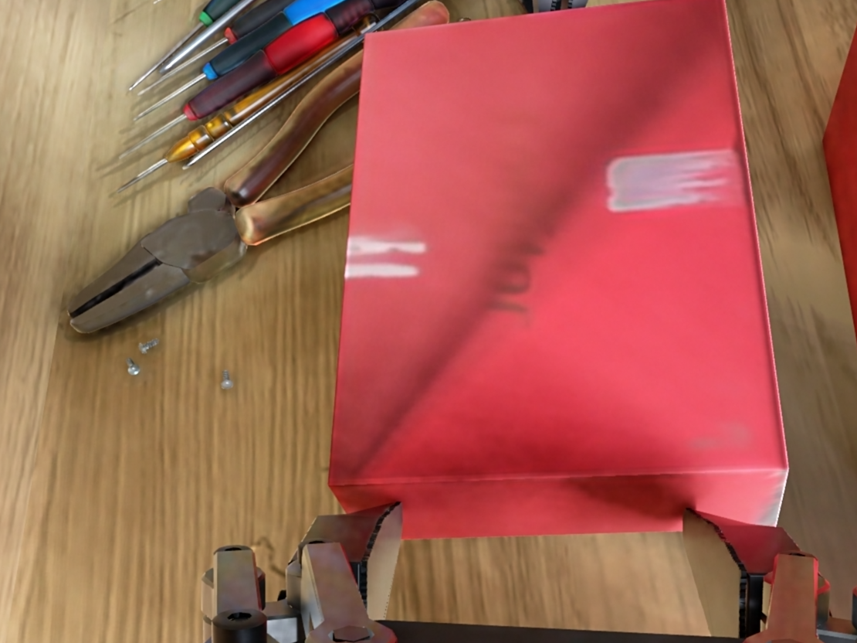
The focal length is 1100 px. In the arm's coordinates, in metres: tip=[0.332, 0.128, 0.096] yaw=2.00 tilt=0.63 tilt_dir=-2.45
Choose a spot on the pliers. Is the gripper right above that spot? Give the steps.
Pliers: pixel (227, 239)
Going straight down, the gripper lands at: (584, 603)
Offset right in the picture ~ -0.122 m
Offset up in the picture ~ 0.125 m
Picture right, in the arm's axes = (cos(yaw), sin(yaw)) = (cos(2.00), sin(2.00)) = (-0.416, 0.909)
Picture up, in the arm's axes = (-sin(yaw), cos(yaw)) = (-0.909, -0.416)
Move = offset right * picture right + offset up * picture up = -0.122 * (-0.416, 0.909) + 0.125 * (-0.909, -0.416) = (-0.063, -0.163) m
Target = tip + move = (0.332, 0.128) + (-0.063, -0.163) = (0.269, -0.035) m
Distance to move = sqrt((-0.063)**2 + (-0.163)**2) = 0.175 m
Lined up (within 0.02 m)? 0.175 >= 0.02, so no
